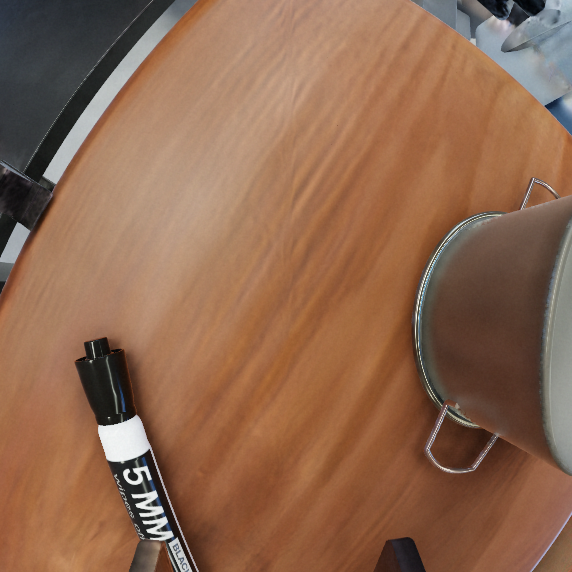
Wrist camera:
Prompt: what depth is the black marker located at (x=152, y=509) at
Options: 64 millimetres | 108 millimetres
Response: 108 millimetres

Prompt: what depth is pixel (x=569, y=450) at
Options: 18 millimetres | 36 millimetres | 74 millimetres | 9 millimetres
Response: 74 millimetres

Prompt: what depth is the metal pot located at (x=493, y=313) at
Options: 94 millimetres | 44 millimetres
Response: 94 millimetres

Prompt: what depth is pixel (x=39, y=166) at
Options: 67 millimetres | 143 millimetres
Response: 143 millimetres

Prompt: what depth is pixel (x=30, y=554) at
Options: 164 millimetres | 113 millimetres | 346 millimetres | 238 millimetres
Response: 113 millimetres

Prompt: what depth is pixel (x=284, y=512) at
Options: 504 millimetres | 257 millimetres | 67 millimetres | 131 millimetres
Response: 131 millimetres

